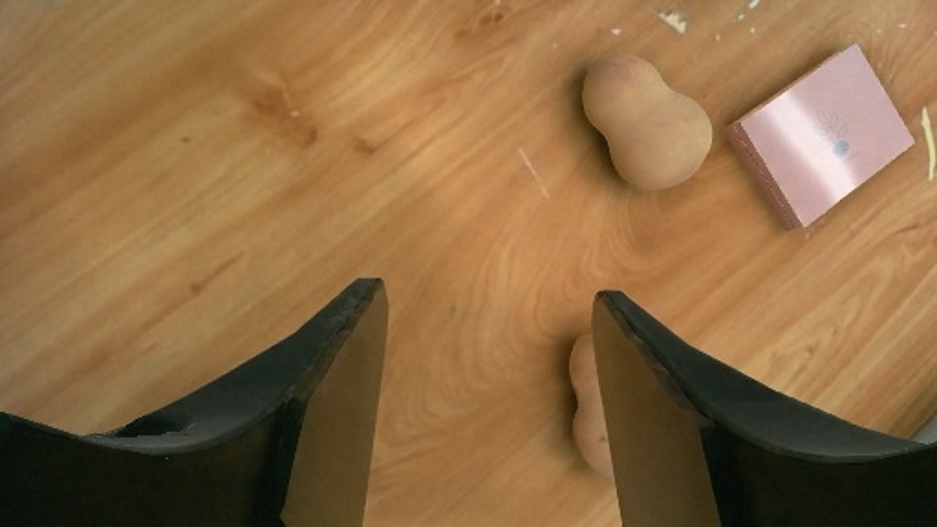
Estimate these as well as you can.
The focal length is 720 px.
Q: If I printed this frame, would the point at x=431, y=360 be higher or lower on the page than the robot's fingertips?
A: lower
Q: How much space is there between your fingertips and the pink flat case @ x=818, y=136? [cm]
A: 22
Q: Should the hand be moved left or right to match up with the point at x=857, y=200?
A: right
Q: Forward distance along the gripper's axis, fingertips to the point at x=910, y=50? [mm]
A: 195
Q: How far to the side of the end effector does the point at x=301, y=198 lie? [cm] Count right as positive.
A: -6
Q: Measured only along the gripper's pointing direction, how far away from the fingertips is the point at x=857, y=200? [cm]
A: 13
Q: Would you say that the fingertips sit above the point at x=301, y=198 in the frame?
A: no
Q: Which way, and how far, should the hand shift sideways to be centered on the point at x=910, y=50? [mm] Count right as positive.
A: 201
